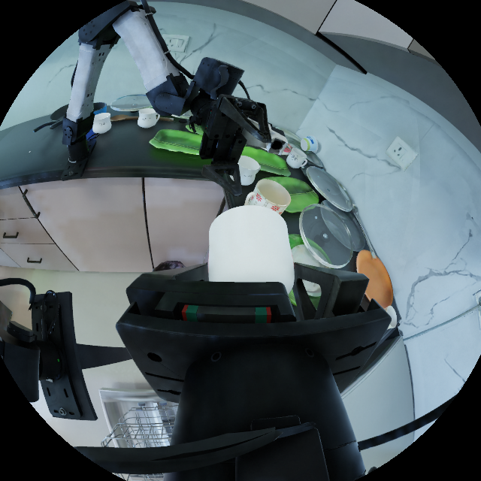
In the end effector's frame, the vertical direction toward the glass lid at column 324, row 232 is down.
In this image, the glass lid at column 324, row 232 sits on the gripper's right.
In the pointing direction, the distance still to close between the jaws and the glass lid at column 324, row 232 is 31.2 cm.
